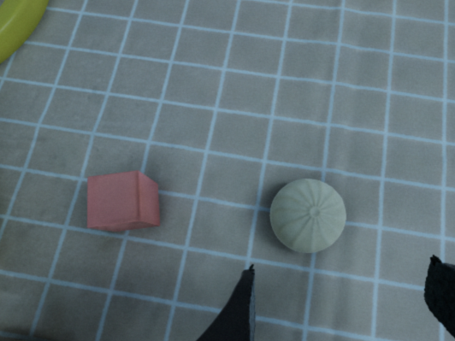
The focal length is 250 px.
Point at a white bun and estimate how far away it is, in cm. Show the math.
Position in the image: (308, 206)
Edge pixels: (281, 189), (334, 242)
Span in the image = √((334 - 281)² + (242 - 189)²) = 75 px
True span ≈ 4.9 cm
Distance = focal length · true span / span in the image = 250 · 4.9 / 75 = 16.3 cm
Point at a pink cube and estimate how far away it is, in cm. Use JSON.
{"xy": [140, 208], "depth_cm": 15.8}
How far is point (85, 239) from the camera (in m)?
0.186
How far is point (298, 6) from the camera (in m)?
0.228
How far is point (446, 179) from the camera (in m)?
0.193
